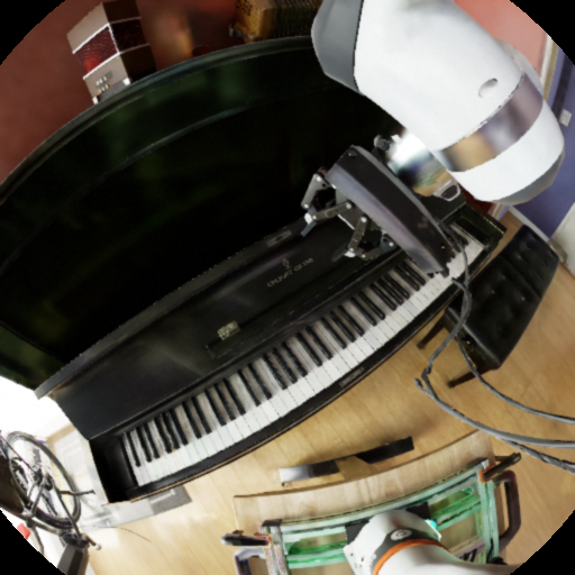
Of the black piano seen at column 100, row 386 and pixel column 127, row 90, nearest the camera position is pixel column 127, row 90.
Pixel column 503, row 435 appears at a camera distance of 0.09 metres.
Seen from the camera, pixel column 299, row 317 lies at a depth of 0.55 metres.
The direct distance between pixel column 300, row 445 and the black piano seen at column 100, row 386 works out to 0.97 metres.
